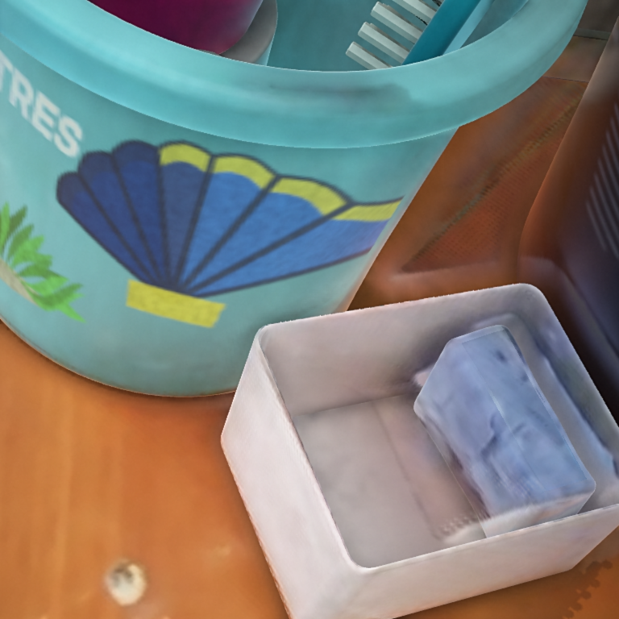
What is the true 3D distance from the blue soap bar at (525, 459) to the spot at pixel (609, 454)? [millimeters] Digits only.
31
What's the depth to the spot at pixel (247, 281)? [millimeters] Digits only.
505
Find the distance between the spot at pixel (383, 322) and the camera. [millimeters] Digits only.
550
Looking at this photo, what's the depth of the blue soap bar at (525, 459)? [millimeters] Digits only.
532
depth of the spot at pixel (609, 454)
[millimeters] Digits only.
544
How much depth separates the spot at pixel (20, 38) from the spot at pixel (608, 526)? [millimeters] Digits only.
121
